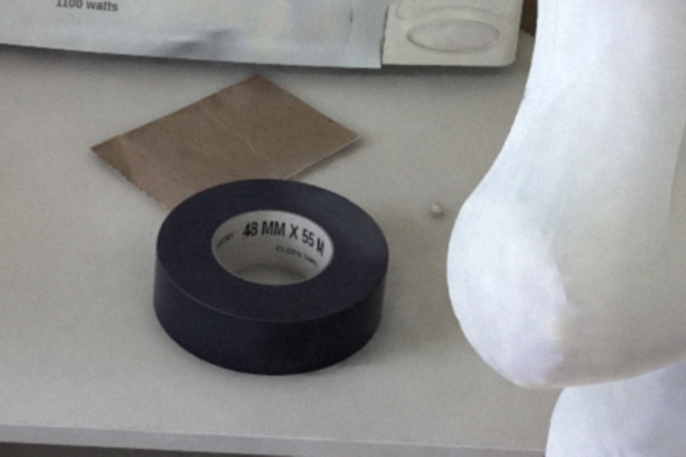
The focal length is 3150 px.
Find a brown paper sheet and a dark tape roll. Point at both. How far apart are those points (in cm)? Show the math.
Brown paper sheet: at (197, 159), depth ≈ 222.1 cm
Dark tape roll: at (285, 341), depth ≈ 202.1 cm
Difference across the image ≈ 13.5 cm
Depth difference = 222.1 - 202.1 = 20.0 cm
Straight-line distance = √(difference across the image² + depth difference²) = √(13.5² + 20.0²) = 24.1 cm
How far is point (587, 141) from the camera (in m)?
1.39
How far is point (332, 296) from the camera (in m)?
2.04
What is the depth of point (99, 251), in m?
2.13
